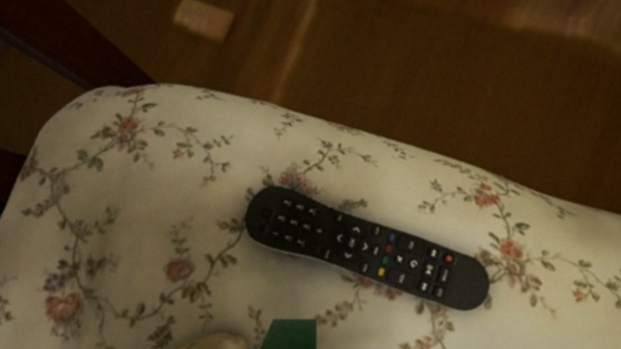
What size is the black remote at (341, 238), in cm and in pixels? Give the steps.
True size ~ 19.3 cm
Endpoints: (247, 207), (489, 288)
Size in pixels = sqrt((489 - 247)**2 + (288 - 207)**2) = 255 px
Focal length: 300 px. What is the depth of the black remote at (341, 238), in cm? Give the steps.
Distance from the camera = focal length * true size / size in pixels = 300 * 19.3 / 255 = 22.7 cm
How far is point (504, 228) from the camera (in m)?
0.246
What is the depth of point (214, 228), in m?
0.262
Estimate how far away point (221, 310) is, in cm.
25.5
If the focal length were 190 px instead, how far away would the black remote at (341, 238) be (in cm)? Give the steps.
Distance from the camera = focal length * true size / size in pixels = 190 * 19.3 / 255 = 14.4 cm
